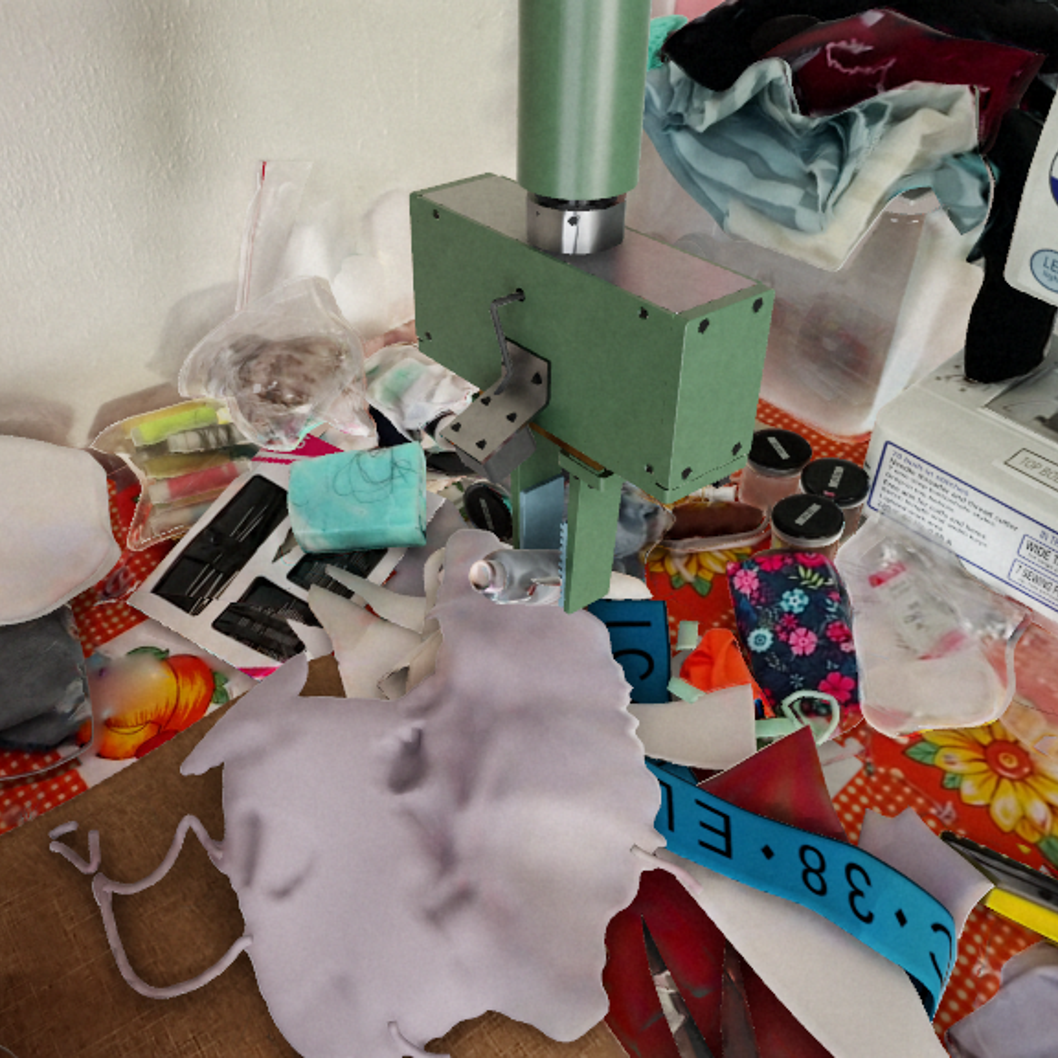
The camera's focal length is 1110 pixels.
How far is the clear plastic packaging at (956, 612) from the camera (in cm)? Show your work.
Physical size ~ 9.4 cm
Endpoints: (852, 631), (1016, 602)
Apparent size = sqrt((1016 - 852)**2 + (631 - 602)**2) = 167 px
Depth = focal length * physical size / apparent size = 1110 * 9.4 / 167 = 62.5 cm
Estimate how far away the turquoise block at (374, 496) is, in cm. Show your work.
Physical size ~ 8.3 cm
Endpoints: (288, 503), (425, 493)
Apparent size = sqrt((425 - 288)**2 + (503 - 493)**2) = 137 px
Depth = focal length * physical size / apparent size = 1110 * 8.3 / 137 = 67.2 cm
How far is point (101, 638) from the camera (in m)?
0.652
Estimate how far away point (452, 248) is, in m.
0.435
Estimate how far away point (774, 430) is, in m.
0.711
